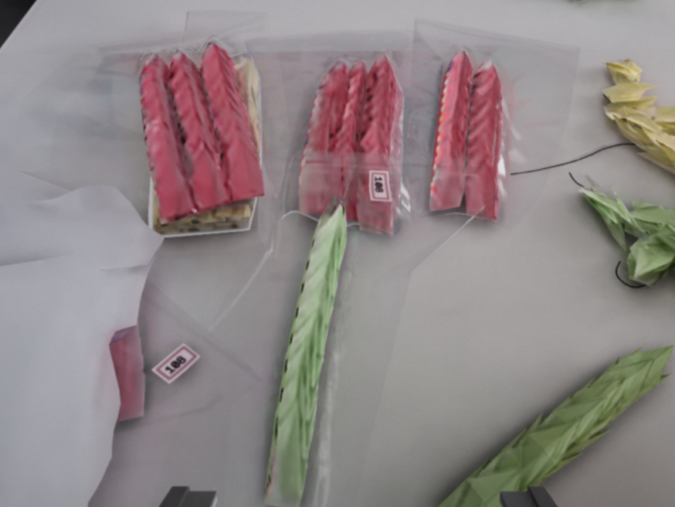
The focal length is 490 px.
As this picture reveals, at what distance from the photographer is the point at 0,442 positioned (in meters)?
0.245

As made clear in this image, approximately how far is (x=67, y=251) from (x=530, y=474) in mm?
305

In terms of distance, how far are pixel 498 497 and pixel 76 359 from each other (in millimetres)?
248

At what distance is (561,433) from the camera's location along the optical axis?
0.265m

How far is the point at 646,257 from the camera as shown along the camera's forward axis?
324 millimetres

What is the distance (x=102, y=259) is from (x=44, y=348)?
6.3 centimetres

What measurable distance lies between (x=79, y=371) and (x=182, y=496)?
0.191m

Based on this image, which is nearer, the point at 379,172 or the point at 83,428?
the point at 83,428

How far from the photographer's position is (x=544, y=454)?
0.260 m

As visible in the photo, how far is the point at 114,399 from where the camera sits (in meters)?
0.283

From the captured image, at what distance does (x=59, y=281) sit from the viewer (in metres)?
0.308

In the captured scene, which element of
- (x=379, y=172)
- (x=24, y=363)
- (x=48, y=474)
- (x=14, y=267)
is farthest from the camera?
(x=379, y=172)

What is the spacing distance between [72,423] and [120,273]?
0.314 ft

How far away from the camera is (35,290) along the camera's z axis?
11.77 inches

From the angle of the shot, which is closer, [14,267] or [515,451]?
[515,451]

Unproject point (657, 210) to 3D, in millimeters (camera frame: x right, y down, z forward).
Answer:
(233, -31, 350)

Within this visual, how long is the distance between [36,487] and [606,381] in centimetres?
31.1

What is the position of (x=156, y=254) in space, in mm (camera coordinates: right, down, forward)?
(-121, 1, 332)

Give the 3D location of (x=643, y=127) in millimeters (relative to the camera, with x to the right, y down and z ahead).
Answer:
(250, -103, 394)

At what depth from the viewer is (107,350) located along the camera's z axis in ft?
1.002

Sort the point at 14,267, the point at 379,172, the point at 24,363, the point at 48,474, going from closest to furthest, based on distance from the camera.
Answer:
the point at 48,474
the point at 24,363
the point at 14,267
the point at 379,172

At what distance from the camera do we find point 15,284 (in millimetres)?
295

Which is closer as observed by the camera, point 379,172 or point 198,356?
point 198,356
